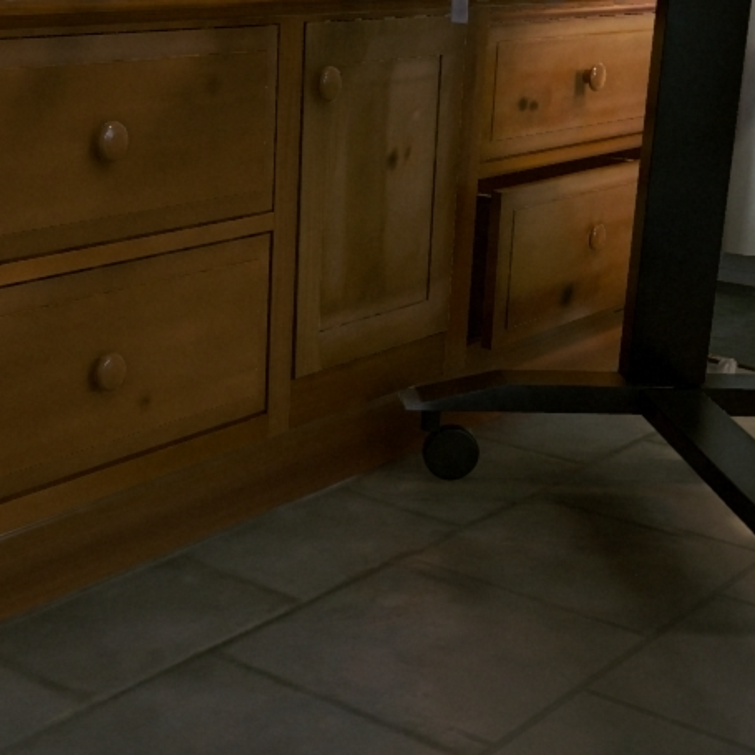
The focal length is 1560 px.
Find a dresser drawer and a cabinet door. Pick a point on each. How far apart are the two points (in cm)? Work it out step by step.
Dresser drawer: pixel (608, 90), depth ≈ 239.9 cm
Cabinet door: pixel (377, 108), depth ≈ 195.0 cm
Difference in the image plane ≈ 41.3 cm
Depth difference = 239.9 - 195.0 = 44.9 cm
Straight-line distance = sqrt(difference in the image plane^2 + depth difference^2) = sqrt(41.3^2 + 44.9^2) = 61.0 cm
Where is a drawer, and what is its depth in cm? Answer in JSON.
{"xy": [22, 112], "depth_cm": 149.5}
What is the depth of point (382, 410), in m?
2.085
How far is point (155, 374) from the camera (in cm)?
172.6
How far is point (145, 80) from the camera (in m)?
1.614
